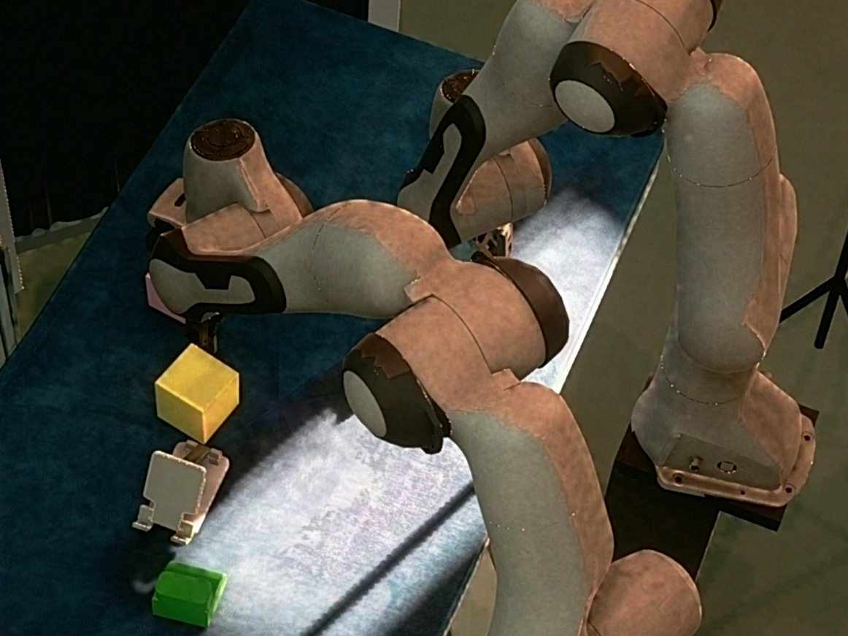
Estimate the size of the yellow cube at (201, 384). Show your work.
Physical size ≈ 9.8 cm
Opposite edges: (175, 426), (217, 360)
Size in the image = sqrt((217 - 175)^2 + (426 - 360)^2) = 78 px
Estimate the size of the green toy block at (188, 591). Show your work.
Physical size ≈ 6.3 cm
Opposite edges: (181, 621), (195, 566)
Size in the image = sqrt((195 - 181)^2 + (621 - 566)^2) = 57 px
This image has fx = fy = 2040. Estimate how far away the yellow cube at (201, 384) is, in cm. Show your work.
Distance from the camera = focal length * physical size / size in the image = 2040 * 9.8 / 78 = 256.3 cm
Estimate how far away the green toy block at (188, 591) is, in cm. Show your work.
Distance from the camera = focal length * physical size / size in the image = 2040 * 6.3 / 57 = 225.5 cm
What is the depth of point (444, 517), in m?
2.415
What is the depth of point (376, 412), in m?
1.791
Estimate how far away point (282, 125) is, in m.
2.743
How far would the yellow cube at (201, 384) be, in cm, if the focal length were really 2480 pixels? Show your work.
Distance from the camera = focal length * physical size / size in the image = 2480 * 9.8 / 78 = 311.6 cm
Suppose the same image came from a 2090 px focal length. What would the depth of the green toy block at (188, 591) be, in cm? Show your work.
Distance from the camera = focal length * physical size / size in the image = 2090 * 6.3 / 57 = 231.0 cm
